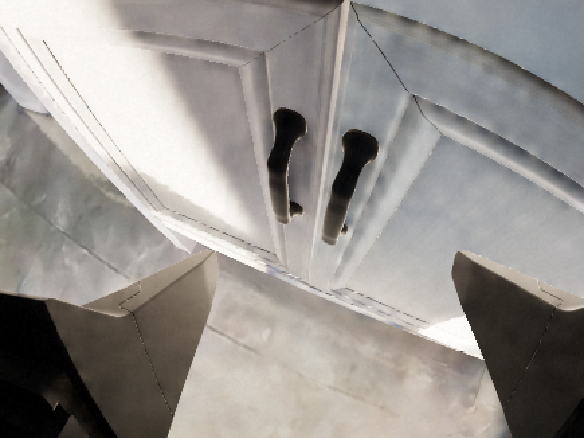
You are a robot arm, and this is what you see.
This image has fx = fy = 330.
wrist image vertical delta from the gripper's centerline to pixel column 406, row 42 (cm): up: 7.7
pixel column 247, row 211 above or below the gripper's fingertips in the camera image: above
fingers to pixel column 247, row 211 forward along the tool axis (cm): 22.6
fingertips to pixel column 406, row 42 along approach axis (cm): 1.4
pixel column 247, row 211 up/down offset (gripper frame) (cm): down: 6.2
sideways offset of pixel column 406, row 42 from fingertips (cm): right: 2.2
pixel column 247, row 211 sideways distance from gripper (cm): left: 7.5
